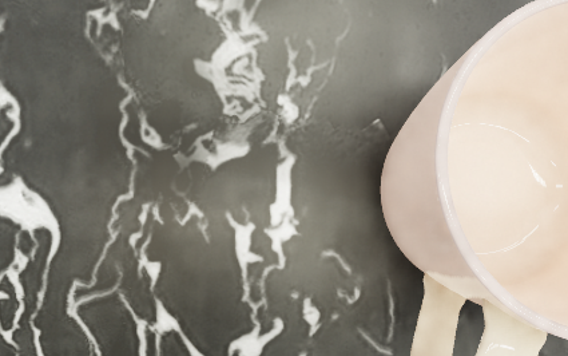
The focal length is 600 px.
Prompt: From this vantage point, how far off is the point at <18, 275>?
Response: Its depth is about 225 millimetres.

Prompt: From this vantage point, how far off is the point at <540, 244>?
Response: Its depth is about 238 millimetres.

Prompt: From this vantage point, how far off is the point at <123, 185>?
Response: Its depth is about 233 millimetres.

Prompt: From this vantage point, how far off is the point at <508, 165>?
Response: Its depth is about 244 millimetres.

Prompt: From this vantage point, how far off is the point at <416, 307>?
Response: Its depth is about 240 millimetres.

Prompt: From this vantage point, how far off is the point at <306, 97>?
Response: Its depth is about 245 millimetres.

